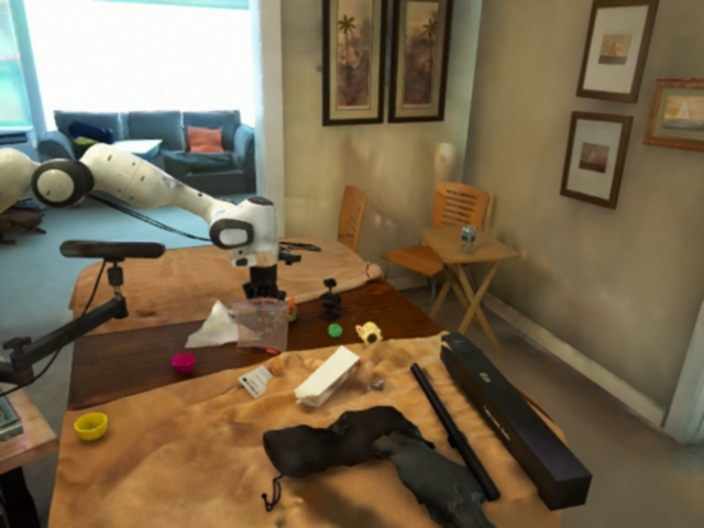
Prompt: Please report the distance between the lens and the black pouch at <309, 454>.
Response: Around 0.98 metres

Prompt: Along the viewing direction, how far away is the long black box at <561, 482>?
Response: Around 0.92 metres

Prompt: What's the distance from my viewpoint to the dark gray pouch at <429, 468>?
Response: Around 0.95 metres

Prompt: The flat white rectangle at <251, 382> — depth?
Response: Around 1.24 metres

